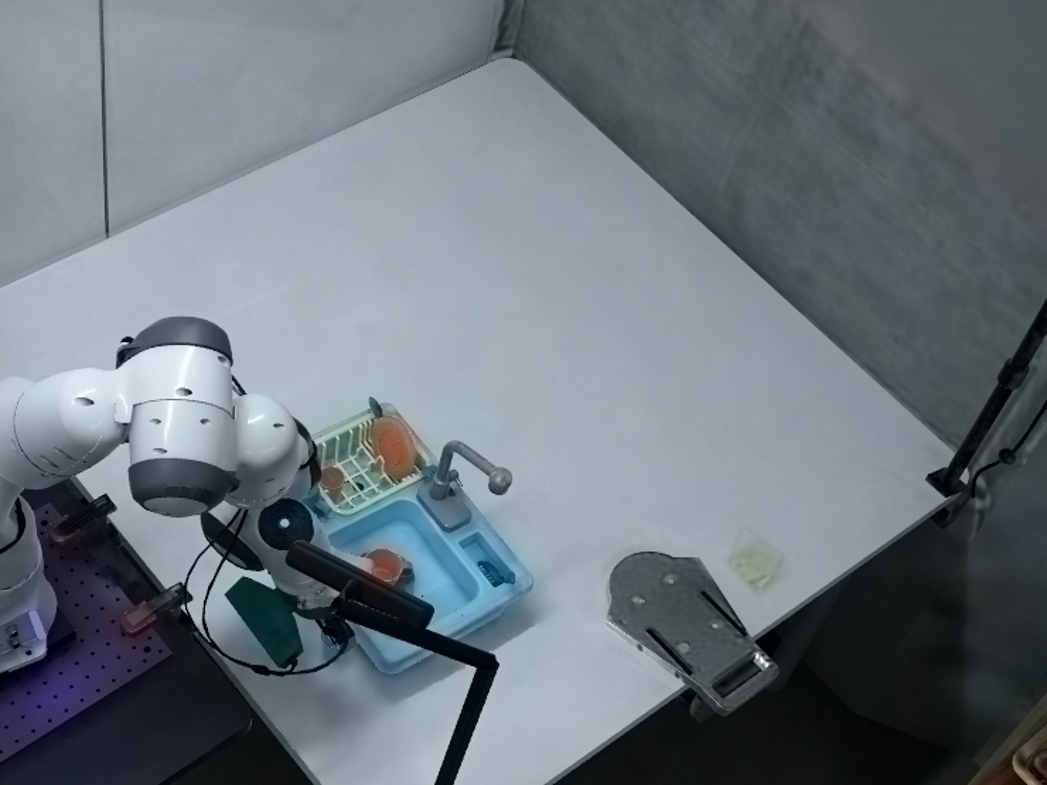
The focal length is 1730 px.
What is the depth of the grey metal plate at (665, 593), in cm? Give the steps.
Actual size: about 28.4 cm
Opposite edges: (626, 557), (736, 708)
Apparent size = sqrt((736 - 626)^2 + (708 - 557)^2) = 187 px
Distance from the camera = focal length * actual size / apparent size = 1730 * 28.4 / 187 = 262.7 cm
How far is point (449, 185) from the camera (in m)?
3.11
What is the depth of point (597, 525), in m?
2.69
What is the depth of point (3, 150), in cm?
265.0
